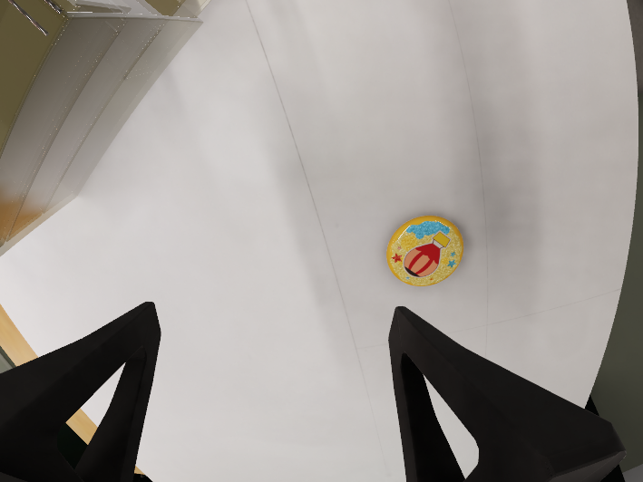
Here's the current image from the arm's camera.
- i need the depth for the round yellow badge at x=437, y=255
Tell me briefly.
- Around 20.4cm.
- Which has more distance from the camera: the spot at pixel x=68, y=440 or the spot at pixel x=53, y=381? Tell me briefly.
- Looks like the spot at pixel x=68, y=440.
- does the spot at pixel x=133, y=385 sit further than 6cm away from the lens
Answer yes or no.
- yes
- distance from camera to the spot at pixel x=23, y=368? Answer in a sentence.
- It's 5.8cm away.
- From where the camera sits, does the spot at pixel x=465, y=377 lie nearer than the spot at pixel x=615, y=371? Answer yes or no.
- yes
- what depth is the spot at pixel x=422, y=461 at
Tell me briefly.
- Somewhere near 9.0cm.
